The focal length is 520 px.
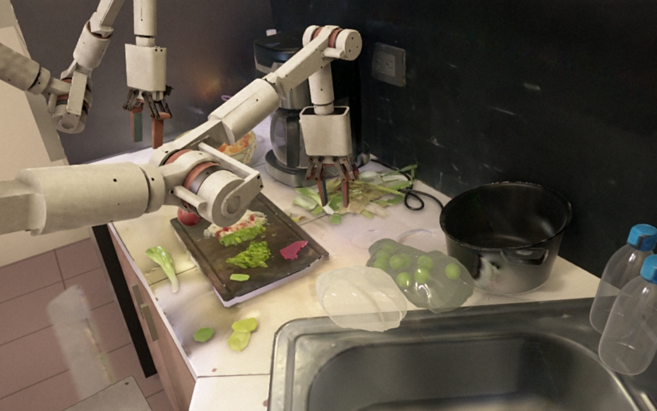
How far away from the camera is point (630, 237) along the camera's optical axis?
69.3 cm

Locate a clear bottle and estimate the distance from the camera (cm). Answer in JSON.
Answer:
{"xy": [625, 320], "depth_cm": 65.7}

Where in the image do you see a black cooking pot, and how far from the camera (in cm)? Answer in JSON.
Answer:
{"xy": [482, 225], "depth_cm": 96.7}

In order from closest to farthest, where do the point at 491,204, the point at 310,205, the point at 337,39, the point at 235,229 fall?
the point at 337,39 → the point at 491,204 → the point at 235,229 → the point at 310,205

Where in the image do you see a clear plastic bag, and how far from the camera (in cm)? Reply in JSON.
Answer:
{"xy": [328, 284], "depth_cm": 80.6}

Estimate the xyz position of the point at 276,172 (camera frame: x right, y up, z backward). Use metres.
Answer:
(-0.121, 0.078, -1.225)

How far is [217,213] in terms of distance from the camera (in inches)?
24.70

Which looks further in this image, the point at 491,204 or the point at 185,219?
the point at 185,219

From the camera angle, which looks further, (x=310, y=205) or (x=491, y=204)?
(x=310, y=205)

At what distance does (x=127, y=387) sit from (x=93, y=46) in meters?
0.846

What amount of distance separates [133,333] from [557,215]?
1.421 metres

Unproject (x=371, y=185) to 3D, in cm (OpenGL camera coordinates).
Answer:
(9.3, 4.4, -113.8)

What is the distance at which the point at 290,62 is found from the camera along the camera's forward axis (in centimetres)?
80.2

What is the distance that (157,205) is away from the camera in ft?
1.981

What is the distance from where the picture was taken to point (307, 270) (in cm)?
92.3

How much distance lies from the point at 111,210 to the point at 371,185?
673 millimetres

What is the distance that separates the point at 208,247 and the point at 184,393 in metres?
0.319

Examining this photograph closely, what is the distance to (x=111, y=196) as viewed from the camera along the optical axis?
21.43 inches

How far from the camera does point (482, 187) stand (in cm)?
94.1

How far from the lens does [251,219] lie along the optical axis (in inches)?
41.50
